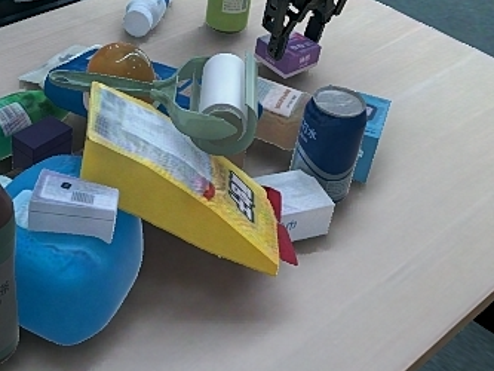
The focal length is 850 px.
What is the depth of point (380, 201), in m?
0.935
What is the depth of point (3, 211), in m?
0.616
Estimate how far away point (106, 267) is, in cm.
71.3
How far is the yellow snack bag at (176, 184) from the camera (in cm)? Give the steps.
Real span ≈ 22.8 cm
Opposite edges: (87, 125), (297, 265)
Span in the image = sqrt((297 - 87)^2 + (265 - 125)^2) = 252 px
Distance from the camera = focal length * real span / span in the image = 850 * 22.8 / 252 = 76.9 cm
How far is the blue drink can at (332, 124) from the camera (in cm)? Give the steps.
Real span ≈ 10.2 cm
Opposite edges: (317, 182), (343, 87)
Span in the image = sqrt((343 - 317)^2 + (182 - 87)^2) = 98 px
Distance from the camera = focal length * real span / span in the image = 850 * 10.2 / 98 = 88.5 cm
